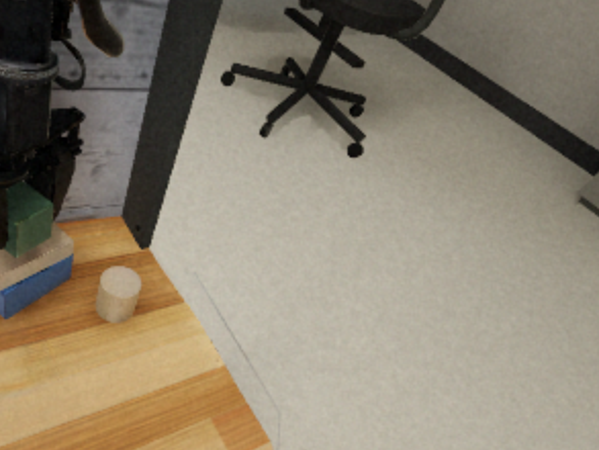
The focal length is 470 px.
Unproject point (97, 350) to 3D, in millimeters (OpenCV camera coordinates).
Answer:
(-145, 88, 292)

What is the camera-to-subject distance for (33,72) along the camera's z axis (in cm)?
19.7

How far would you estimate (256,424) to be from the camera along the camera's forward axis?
1.020 ft

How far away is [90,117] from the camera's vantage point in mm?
316

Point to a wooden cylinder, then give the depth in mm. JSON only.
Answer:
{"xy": [121, 287], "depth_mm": 305}

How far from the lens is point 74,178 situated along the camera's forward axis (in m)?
0.341

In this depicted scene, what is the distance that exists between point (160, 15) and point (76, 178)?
13.4cm

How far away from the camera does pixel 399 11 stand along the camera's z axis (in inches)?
68.75

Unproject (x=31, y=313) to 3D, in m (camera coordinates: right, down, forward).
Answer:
(-0.192, 0.063, 0.288)

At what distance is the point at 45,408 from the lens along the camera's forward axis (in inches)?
9.76

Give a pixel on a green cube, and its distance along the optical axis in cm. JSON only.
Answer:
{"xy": [23, 199], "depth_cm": 25.4}

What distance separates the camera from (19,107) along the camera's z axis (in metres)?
0.208

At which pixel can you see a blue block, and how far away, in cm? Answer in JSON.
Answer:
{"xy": [1, 301], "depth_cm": 26.4}

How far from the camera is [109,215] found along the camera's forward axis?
15.36 inches
